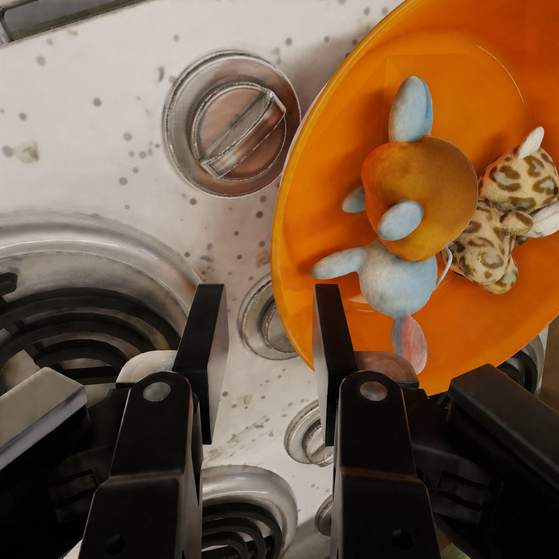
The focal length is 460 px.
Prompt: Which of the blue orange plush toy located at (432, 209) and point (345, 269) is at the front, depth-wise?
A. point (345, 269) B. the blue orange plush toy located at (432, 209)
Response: B. the blue orange plush toy located at (432, 209)

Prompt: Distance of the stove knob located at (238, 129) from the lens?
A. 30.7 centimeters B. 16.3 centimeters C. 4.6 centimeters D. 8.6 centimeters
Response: B. 16.3 centimeters

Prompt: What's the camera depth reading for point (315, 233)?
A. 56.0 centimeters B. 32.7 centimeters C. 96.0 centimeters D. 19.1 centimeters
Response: D. 19.1 centimeters

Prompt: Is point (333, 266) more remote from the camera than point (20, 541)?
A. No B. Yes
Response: B. Yes

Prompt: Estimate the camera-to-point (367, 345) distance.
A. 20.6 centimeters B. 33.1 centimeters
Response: A. 20.6 centimeters

